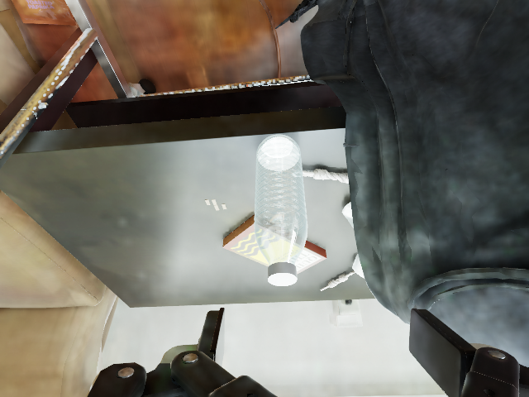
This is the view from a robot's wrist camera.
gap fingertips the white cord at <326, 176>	33.7 centimeters
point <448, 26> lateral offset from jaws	21.4 centimeters to the right
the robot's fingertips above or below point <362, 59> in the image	below
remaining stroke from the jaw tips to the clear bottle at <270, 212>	19.0 centimeters
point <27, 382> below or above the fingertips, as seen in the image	below
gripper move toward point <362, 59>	13.3 centimeters to the right; 22.8 centimeters up; 34.2 centimeters forward
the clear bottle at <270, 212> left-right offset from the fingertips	1.1 centimeters to the left
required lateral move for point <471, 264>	right
